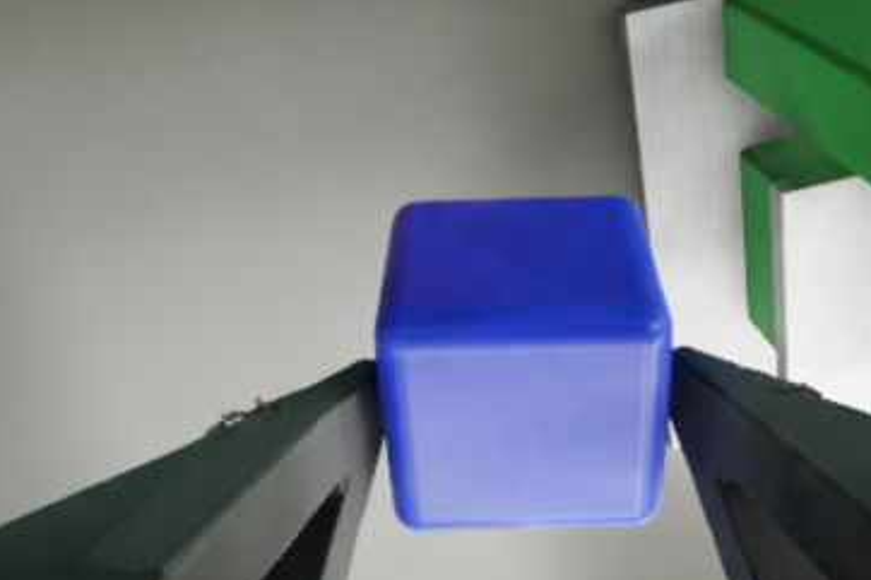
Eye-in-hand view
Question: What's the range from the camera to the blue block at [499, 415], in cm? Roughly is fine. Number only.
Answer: 14

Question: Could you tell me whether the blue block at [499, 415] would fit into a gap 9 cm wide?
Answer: yes

